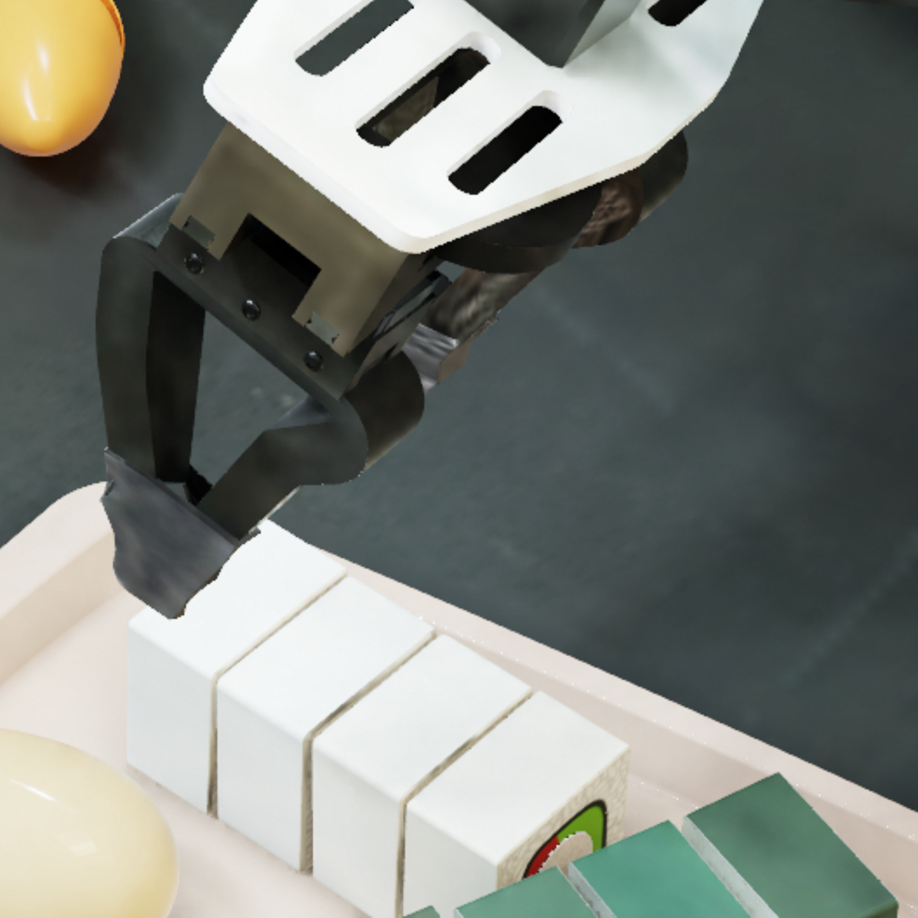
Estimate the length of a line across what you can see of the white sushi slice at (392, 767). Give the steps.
Physical span: about 5.0 cm
Edge pixels: (323, 886), (464, 647)
Span in the image = sqrt((464 - 323)^2 + (886 - 647)^2) = 277 px
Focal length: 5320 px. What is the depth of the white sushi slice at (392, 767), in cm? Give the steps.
Distance = focal length * physical span / span in the image = 5320 * 5.0 / 277 = 96.0 cm
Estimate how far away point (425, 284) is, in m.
0.825
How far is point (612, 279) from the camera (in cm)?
108.4
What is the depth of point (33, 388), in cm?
106.0
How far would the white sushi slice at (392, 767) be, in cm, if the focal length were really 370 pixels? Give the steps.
Distance = focal length * physical span / span in the image = 370 * 5.0 / 277 = 6.7 cm
